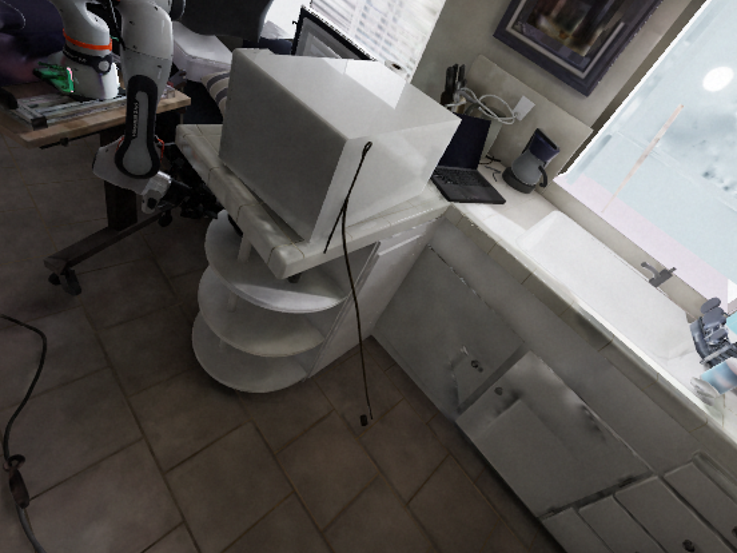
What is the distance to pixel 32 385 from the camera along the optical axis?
1400mm

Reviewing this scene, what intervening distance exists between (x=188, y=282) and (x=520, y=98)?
5.867ft

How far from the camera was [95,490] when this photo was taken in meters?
1.296

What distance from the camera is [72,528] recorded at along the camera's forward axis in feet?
4.039

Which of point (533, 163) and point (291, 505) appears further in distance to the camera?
point (533, 163)

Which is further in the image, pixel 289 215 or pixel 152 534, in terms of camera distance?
pixel 152 534

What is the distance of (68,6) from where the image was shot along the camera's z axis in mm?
1056

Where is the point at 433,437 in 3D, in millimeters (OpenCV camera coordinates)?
(309, 723, 1785)

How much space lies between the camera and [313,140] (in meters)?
0.767

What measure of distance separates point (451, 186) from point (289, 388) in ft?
3.584

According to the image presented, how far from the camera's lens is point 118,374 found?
4.973 ft

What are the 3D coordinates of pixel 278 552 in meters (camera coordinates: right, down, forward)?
(-0.279, 0.878, 1.348)

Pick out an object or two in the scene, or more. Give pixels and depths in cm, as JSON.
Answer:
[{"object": "dish rack", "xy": [712, 321], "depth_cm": 124.7}, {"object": "soap bottle", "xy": [718, 377], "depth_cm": 110.3}, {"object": "white microwave", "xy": [302, 106], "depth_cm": 74.9}]

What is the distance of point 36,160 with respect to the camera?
6.576ft

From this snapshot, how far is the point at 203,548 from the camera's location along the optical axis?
50.98 inches

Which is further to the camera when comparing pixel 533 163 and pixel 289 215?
pixel 533 163

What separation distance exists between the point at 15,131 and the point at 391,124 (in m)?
1.097

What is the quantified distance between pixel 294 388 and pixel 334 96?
4.162ft
